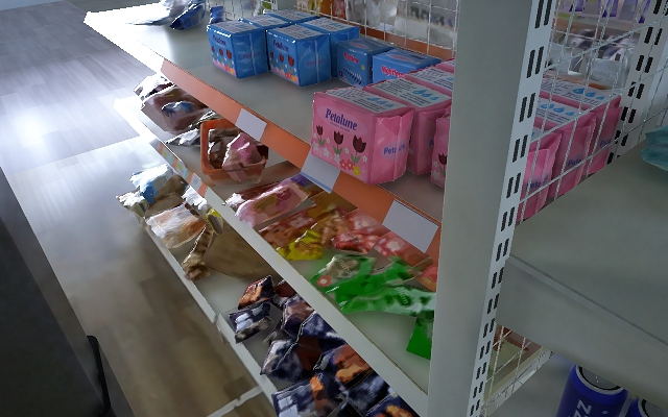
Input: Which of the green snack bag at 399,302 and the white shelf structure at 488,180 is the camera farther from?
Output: The green snack bag.
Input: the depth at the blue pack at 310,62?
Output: Around 995 mm.
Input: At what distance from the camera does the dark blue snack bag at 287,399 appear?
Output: Around 1254 mm.
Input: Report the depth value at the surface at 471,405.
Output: Around 544 mm.
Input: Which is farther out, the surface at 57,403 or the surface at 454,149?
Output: The surface at 57,403.
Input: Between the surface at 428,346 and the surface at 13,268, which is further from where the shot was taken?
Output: The surface at 428,346.
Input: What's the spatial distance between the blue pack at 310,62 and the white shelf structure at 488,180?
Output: Around 689 mm.
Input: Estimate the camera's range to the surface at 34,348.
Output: Around 516 mm.
